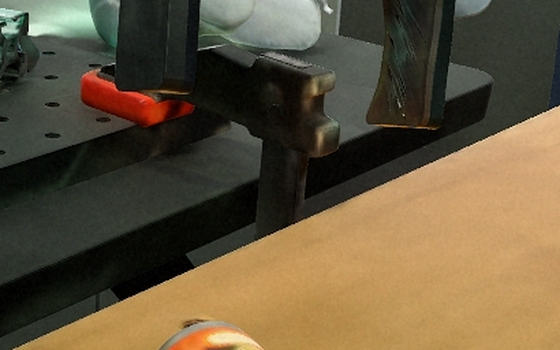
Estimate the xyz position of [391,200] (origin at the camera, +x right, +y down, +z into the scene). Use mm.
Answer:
(38, 9, 494)

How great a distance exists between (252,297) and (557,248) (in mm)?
110

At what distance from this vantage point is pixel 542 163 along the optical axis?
54.2 cm

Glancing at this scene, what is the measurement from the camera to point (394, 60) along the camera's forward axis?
325mm

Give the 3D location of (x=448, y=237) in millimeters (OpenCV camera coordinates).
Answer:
(54, 20, 465)

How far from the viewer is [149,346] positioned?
0.379 m

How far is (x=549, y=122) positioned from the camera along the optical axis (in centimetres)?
59.2

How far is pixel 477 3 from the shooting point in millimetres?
320

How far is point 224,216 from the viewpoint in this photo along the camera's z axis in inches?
19.72

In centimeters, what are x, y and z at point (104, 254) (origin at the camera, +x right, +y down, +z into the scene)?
(-5.4, 2.5, 45.0)

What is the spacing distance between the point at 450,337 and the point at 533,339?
0.023 m

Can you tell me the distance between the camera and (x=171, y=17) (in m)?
0.276

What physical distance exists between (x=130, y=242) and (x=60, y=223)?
0.074ft

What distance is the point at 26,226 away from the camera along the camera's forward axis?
0.456 meters

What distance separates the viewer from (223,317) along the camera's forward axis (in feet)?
1.307
